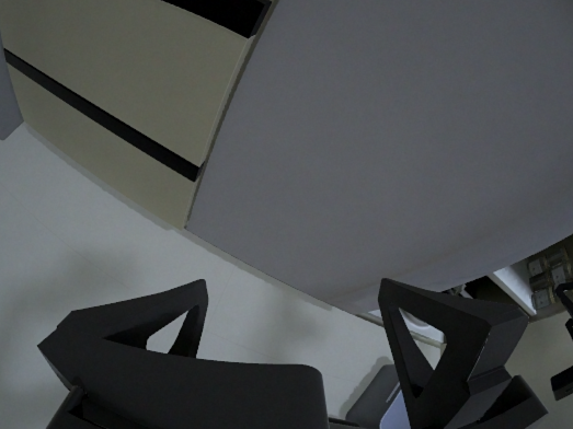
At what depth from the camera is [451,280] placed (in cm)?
39.8

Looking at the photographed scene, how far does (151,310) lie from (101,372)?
0.107 feet

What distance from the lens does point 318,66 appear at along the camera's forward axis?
0.207m

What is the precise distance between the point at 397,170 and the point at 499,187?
0.128 metres

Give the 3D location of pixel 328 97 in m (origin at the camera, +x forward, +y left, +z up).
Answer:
(0.229, -0.040, 0.110)

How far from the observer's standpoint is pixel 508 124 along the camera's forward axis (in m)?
0.175

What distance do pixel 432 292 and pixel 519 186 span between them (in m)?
0.255

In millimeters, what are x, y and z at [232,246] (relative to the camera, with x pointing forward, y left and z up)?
(543, 113, -68)

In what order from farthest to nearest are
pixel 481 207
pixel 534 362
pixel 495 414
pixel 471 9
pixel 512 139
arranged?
pixel 534 362 → pixel 481 207 → pixel 512 139 → pixel 471 9 → pixel 495 414

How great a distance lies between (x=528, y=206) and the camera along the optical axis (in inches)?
9.00

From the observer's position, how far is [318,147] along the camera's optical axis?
0.280m

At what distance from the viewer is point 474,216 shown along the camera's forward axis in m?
0.275

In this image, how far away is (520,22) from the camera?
0.105m

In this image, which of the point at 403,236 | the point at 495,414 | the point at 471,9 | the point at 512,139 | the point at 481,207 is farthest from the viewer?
the point at 403,236

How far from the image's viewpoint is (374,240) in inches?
14.82

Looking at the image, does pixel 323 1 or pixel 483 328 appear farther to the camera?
pixel 323 1

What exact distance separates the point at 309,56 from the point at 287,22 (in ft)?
0.121

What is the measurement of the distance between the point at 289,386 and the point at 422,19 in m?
0.233

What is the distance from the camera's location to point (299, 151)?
29.3cm

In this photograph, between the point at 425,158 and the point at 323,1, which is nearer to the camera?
the point at 323,1

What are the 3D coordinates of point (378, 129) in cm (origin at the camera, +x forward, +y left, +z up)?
(23.8, -9.1, 8.3)

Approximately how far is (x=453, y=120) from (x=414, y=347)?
0.668 feet

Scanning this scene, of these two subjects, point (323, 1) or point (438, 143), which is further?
point (438, 143)
